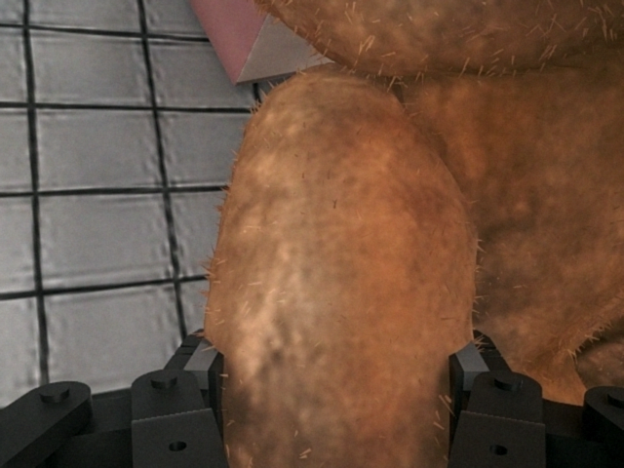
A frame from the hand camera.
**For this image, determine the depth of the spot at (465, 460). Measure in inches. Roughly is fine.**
About 3 inches

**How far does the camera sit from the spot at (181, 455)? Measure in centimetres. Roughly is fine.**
About 8 centimetres

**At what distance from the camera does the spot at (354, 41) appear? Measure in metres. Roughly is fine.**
About 0.13 metres

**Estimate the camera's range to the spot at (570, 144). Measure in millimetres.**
About 139 millimetres

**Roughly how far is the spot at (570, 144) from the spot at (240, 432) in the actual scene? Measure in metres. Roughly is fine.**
About 0.10 metres

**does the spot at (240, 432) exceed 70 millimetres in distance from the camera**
Yes

